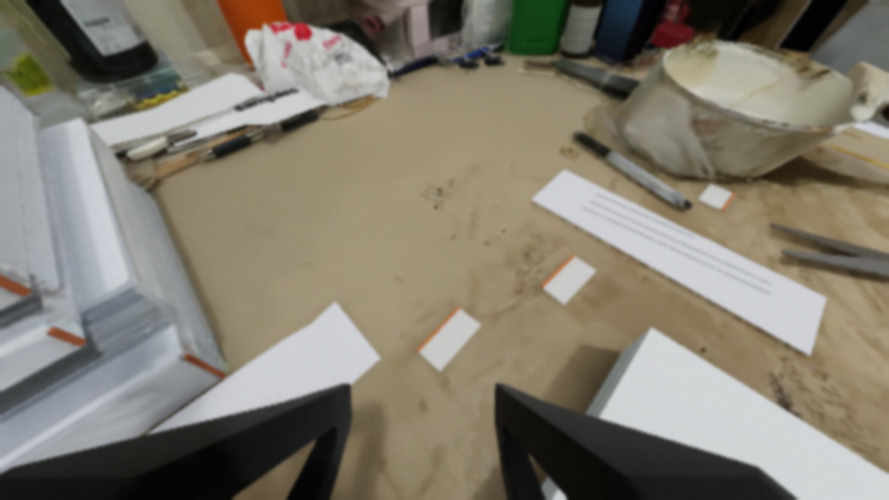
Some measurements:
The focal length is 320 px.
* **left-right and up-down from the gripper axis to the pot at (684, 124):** 21 centimetres to the right, then 14 centimetres up
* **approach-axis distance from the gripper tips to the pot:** 18 centimetres
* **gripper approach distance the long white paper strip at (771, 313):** 10 centimetres
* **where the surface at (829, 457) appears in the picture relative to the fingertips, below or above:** below
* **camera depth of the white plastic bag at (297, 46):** 37 centimetres
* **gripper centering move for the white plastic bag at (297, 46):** 16 centimetres to the left, then 26 centimetres up
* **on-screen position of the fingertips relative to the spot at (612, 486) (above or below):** above
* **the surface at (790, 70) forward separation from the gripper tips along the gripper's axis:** 22 centimetres
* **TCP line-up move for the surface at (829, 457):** 17 centimetres to the right, then 4 centimetres down
